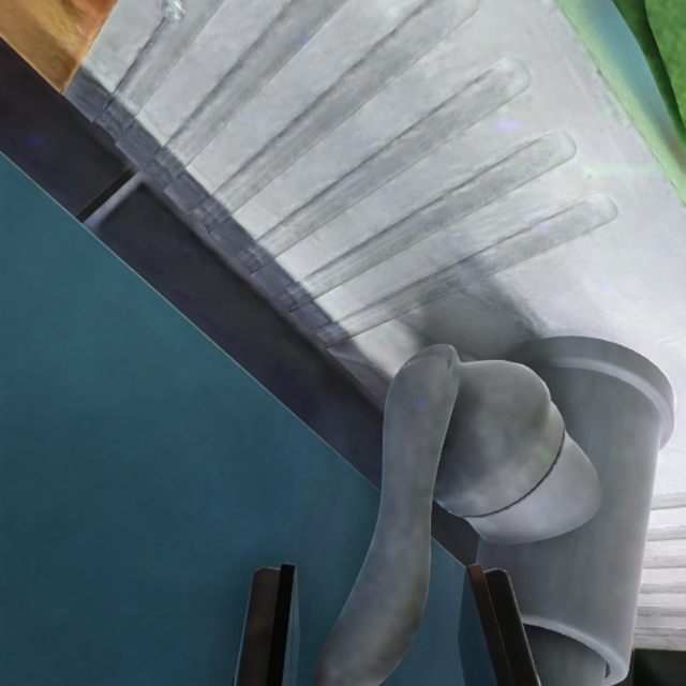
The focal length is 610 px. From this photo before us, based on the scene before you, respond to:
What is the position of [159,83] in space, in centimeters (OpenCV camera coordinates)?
(-4.8, -6.7, 15.9)

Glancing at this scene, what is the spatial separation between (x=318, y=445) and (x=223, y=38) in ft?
0.327

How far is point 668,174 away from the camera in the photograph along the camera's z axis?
0.130 meters

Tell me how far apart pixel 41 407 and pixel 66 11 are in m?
0.104

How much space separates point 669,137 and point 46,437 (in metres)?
0.159

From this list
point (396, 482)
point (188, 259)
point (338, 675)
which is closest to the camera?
point (338, 675)

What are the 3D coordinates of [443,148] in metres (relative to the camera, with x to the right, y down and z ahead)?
(0.023, -0.045, 0.142)

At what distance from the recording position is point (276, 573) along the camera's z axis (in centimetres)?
10.5

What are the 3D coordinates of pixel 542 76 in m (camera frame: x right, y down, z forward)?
(0.040, -0.053, 0.123)

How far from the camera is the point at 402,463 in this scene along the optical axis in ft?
0.384

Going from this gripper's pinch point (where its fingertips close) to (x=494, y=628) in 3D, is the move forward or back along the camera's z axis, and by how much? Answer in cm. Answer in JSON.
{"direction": "back", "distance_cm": 1.8}

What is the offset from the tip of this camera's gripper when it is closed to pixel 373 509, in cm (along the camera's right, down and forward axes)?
(0.1, -0.3, 4.6)

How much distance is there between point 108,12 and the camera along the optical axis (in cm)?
14.8

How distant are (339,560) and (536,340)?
0.266 ft

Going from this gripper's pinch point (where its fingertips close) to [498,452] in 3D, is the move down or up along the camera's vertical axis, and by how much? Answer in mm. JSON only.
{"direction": "up", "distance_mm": 24}

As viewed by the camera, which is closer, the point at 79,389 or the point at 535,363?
the point at 79,389

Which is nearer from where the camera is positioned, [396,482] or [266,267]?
[396,482]

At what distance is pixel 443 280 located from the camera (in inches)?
6.77

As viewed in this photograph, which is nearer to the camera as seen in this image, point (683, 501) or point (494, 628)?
point (494, 628)

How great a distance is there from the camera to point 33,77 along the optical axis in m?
0.168

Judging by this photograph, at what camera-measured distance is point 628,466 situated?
14.6cm

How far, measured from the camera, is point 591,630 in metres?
0.122

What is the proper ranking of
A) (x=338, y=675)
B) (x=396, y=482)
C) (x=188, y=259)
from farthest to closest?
(x=188, y=259) > (x=396, y=482) > (x=338, y=675)

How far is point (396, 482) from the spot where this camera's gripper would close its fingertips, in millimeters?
20

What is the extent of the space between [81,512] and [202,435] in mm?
29

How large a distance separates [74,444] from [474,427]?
0.077 m

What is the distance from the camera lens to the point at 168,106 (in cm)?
16.2
